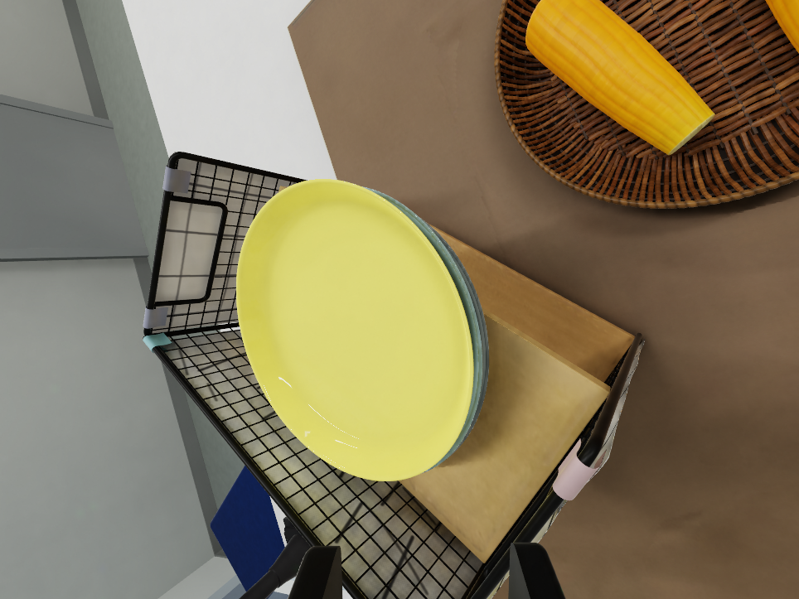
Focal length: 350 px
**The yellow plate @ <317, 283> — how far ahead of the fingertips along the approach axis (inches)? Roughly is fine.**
The yellow plate @ <317, 283> is 7 inches ahead.

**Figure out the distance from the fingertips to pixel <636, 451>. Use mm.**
That's about 320 millimetres.

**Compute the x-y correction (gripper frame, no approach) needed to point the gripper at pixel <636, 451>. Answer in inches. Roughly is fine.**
Move 8 inches to the right and 5 inches down.

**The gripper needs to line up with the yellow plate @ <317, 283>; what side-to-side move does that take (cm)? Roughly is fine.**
Probably 7 centimetres to the left.

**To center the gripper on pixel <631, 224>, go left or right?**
Easy: right.

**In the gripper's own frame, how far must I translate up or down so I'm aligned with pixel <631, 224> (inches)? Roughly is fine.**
Move 3 inches up.

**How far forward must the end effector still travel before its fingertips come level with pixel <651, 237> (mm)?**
Around 231 millimetres forward.

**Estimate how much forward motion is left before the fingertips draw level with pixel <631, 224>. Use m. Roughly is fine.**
About 0.24 metres.

